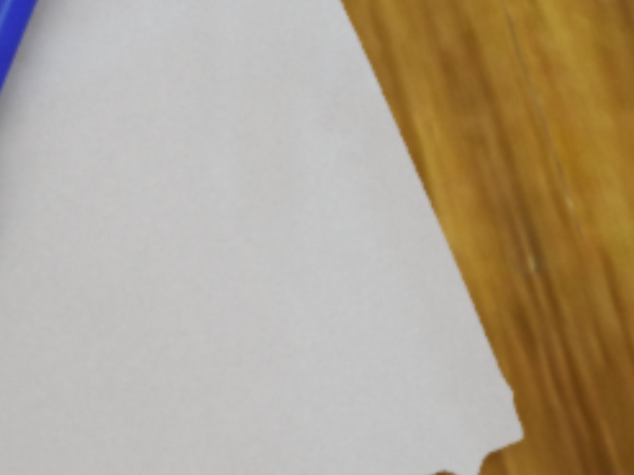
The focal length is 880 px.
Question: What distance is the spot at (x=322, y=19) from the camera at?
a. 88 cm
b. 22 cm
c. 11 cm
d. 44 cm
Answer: b

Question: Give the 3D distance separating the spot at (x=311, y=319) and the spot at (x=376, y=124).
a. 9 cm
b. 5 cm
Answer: b

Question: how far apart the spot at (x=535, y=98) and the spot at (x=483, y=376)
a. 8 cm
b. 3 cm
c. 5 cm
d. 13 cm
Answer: a

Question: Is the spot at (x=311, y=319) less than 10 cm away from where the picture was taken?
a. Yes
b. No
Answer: b

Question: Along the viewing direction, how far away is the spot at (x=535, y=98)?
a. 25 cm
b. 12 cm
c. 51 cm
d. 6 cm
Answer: a

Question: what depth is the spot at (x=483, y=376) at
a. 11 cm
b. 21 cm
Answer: b

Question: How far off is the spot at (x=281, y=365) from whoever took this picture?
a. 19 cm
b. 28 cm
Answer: a

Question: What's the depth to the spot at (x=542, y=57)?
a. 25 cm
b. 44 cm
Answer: a

